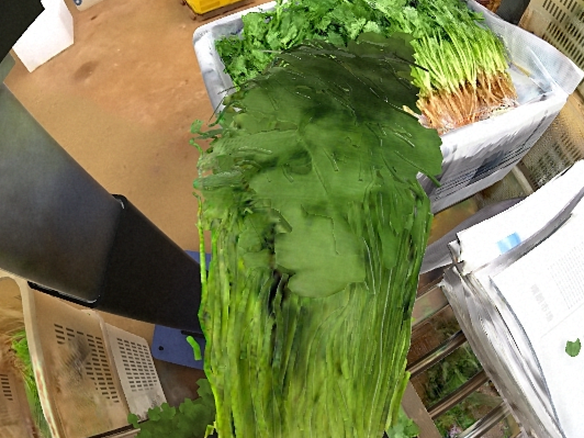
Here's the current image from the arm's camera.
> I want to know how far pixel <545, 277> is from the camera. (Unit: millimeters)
That's 222 millimeters.
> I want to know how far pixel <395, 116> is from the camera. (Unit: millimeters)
That's 160 millimeters.
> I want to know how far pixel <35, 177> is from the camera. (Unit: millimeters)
That's 255 millimeters.
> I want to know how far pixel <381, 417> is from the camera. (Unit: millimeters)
That's 119 millimeters.
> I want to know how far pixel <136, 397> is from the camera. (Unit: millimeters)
That's 800 millimeters.
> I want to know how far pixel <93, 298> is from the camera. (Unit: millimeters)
That's 373 millimeters.
